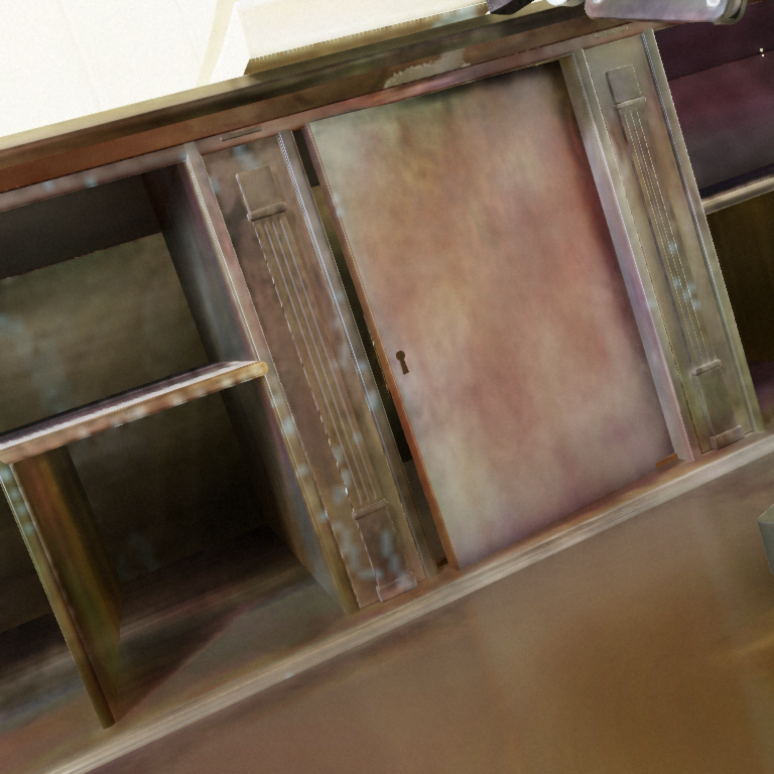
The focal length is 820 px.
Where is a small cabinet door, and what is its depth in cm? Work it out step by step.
Pixel: (450, 227)
Edges: (429, 93), (560, 518)
Size in the image = sqrt((560 - 429)^2 + (518 - 93)^2) = 445 px
Actual size ≈ 22.2 cm
Depth = focal length * actual size / size in the image = 820 * 22.2 / 445 = 40.9 cm
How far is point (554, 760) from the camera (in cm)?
24.4
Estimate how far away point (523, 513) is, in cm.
41.6
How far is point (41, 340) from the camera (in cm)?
57.2
